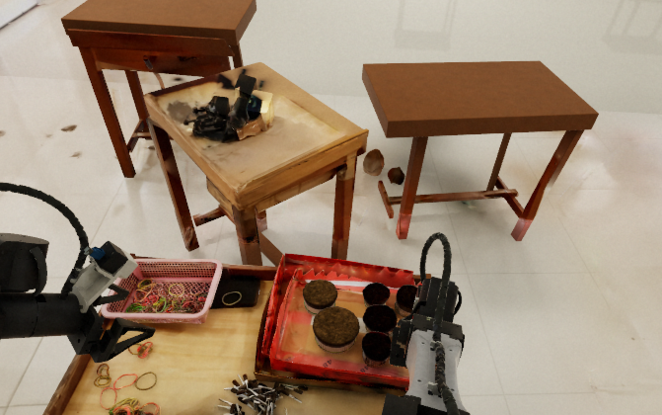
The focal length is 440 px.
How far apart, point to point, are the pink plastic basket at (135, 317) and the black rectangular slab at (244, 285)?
9.5 inches
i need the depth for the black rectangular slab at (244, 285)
41.1 inches
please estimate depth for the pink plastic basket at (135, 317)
36.0 inches
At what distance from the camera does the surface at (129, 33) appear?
80.6 inches
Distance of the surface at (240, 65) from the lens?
92.9 inches
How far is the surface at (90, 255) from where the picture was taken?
22.9 inches
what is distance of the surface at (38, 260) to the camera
21.2 inches
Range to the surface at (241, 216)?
54.0 inches
